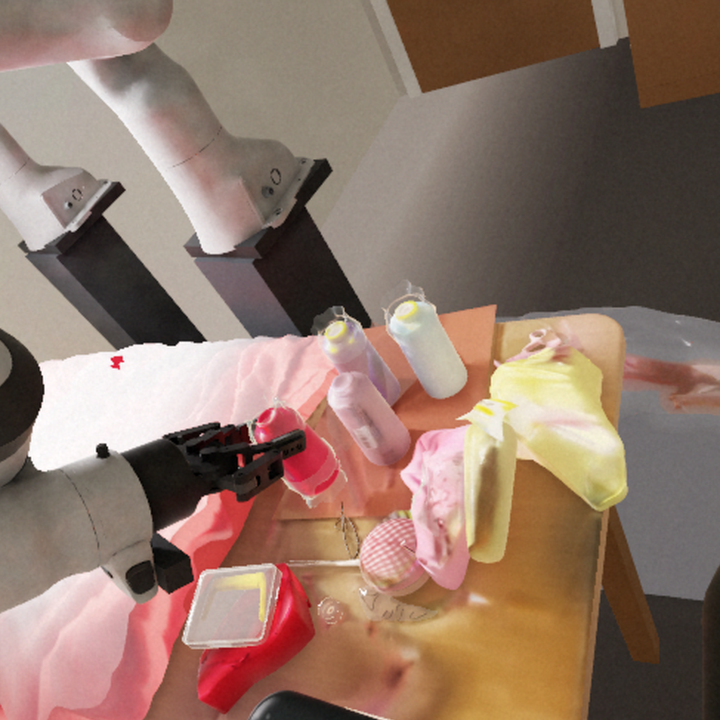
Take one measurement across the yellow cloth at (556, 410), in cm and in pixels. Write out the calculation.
Actual size ≈ 15.0 cm
Endpoints: (495, 370), (624, 455)
Apparent size = √((624 - 495)² + (455 - 370)²) = 154 px
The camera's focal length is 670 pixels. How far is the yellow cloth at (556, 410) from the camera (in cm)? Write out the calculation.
Depth = focal length × actual size / apparent size = 670 × 15.0 / 154 = 65.3 cm
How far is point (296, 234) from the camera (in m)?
1.04
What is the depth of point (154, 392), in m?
0.94
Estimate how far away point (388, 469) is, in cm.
73.8
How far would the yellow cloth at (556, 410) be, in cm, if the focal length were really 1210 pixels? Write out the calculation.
Depth = focal length × actual size / apparent size = 1210 × 15.0 / 154 = 117.9 cm
